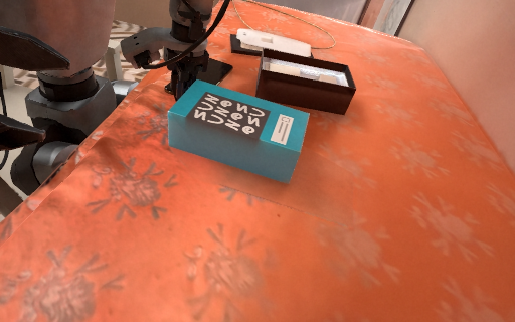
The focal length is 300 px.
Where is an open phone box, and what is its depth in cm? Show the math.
Location: (300, 88)
Edge pixels: (258, 73), (354, 92)
Apparent span = √((354 - 258)² + (92 - 73)²) = 98 px
Actual span ≈ 18.3 cm
Distance = focal length · actual span / apparent span = 300 · 18.3 / 98 = 56.0 cm
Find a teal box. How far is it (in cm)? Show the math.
Location: (215, 123)
Edge pixels: (169, 109), (301, 149)
Apparent span = √((301 - 169)² + (149 - 109)²) = 138 px
Actual span ≈ 18.4 cm
Distance = focal length · actual span / apparent span = 300 · 18.4 / 138 = 40.0 cm
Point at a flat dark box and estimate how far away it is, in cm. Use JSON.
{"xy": [234, 45], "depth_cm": 72.0}
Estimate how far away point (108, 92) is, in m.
0.58
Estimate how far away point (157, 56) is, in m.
0.43
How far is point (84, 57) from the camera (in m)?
0.47
